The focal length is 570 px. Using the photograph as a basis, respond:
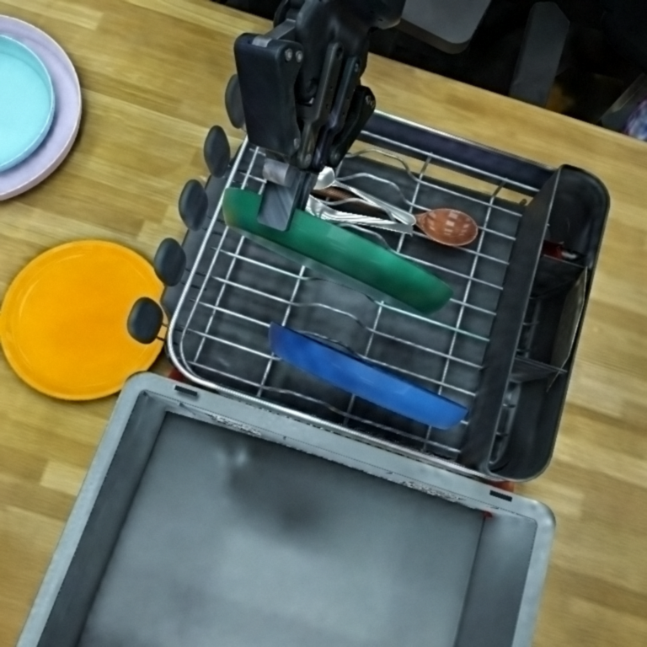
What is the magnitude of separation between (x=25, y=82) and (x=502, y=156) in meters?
0.560

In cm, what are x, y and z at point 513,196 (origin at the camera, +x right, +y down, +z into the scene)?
(23.3, -15.6, 70.2)

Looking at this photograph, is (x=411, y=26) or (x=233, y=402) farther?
(x=411, y=26)

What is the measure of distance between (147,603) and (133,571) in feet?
0.111

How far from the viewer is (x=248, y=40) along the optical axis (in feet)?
0.907

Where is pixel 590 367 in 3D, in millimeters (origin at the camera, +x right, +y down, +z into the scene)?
(308, 51, 658)

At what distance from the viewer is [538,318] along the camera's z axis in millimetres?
595

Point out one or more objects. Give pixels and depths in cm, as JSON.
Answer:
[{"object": "green plate", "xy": [353, 249], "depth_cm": 34.0}, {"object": "blue plate", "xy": [331, 366], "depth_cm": 41.3}, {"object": "brown wooden spoon", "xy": [453, 234], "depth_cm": 62.4}, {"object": "cutlery holder", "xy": [531, 375], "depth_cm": 54.5}]

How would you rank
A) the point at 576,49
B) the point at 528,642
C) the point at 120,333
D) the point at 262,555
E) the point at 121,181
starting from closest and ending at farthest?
the point at 528,642, the point at 262,555, the point at 120,333, the point at 121,181, the point at 576,49

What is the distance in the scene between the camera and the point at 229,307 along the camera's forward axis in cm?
61.9

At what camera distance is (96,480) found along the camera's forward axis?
47.7cm

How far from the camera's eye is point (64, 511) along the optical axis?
0.580 metres

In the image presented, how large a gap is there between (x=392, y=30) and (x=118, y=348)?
1.215 m

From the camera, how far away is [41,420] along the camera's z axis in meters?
0.599

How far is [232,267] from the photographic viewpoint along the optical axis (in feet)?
1.970

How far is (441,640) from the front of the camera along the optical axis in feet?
1.892

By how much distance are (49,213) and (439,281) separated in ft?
1.606

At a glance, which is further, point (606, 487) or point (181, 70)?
point (181, 70)
